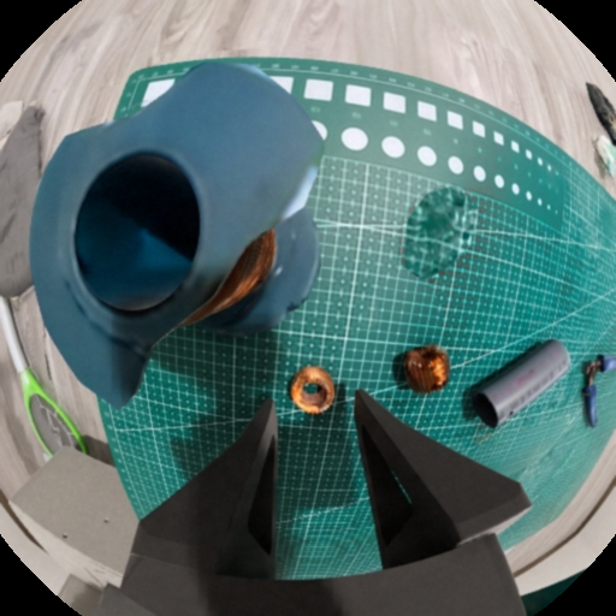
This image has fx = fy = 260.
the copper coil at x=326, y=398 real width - 18 millimetres
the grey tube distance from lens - 105 millimetres
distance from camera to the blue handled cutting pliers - 129 millimetres
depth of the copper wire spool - 36 millimetres
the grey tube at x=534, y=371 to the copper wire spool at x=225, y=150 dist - 166 millimetres
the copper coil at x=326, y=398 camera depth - 109 millimetres
